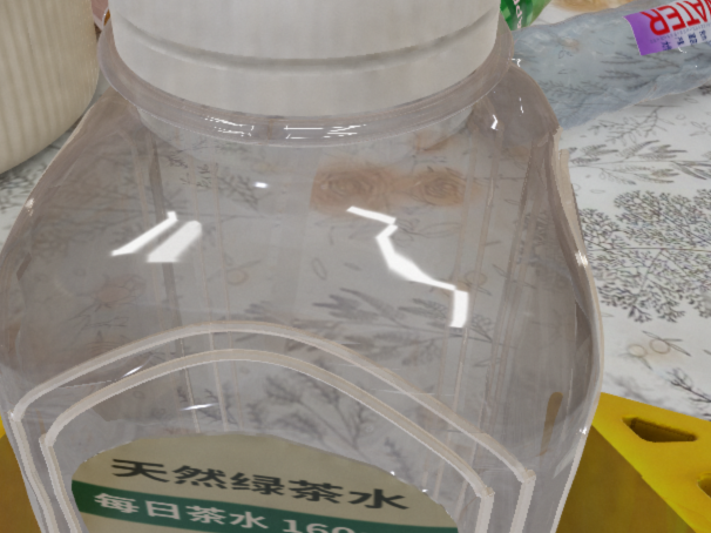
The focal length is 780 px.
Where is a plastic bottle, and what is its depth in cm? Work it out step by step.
Position in the image: (605, 75)
Endpoints: (623, 4), (648, 100)
Size in the image = sqrt((648 - 623)^2 + (100 - 4)^2) = 99 px
True size: about 5.2 cm
Depth = focal length * true size / size in the image = 780 * 5.2 / 99 = 41.0 cm
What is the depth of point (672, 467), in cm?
6.9
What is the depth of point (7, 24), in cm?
34.6
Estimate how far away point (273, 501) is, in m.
0.066
